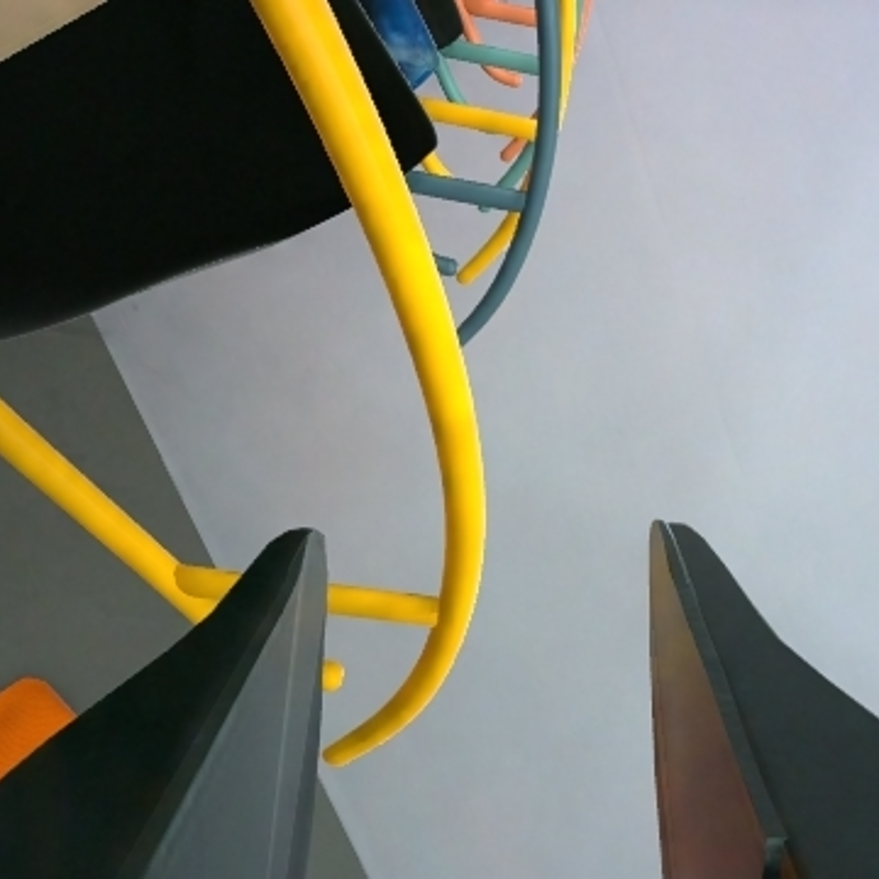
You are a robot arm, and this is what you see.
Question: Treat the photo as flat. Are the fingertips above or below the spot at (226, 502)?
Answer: In the photo, the fingertips are below the spot at (226, 502).

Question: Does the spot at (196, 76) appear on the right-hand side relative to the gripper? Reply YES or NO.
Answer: NO

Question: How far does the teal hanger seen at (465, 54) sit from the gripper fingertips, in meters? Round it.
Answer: Around 0.34 meters to the teal hanger seen at (465, 54).

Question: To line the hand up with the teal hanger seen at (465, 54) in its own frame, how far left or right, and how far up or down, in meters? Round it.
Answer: The alignment correction needed for the teal hanger seen at (465, 54) in the end effector's frame is 0.02 meters to the left and 0.07 meters up.

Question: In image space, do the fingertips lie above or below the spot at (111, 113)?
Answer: The fingertips appear below the spot at (111, 113) in the picture.

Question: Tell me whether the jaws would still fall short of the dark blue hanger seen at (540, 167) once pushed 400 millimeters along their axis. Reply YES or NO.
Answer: NO

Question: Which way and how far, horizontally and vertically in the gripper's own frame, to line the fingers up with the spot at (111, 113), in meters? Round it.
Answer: In the tool frame, pointing the fingers straight at the spot at (111, 113) calls for a shift of 0.12 meters to the left and 0.06 meters up.

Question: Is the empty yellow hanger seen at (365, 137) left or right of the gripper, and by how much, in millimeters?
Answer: 15 millimeters to the left, approximately.

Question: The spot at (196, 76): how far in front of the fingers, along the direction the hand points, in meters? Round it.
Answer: Roughly 0.20 meters.

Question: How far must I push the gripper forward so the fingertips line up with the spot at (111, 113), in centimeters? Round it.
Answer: Approximately 20 centimeters.

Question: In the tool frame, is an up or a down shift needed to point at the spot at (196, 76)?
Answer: In the gripper frame, pointing straight at the spot at (196, 76) requires the gripper to move up.

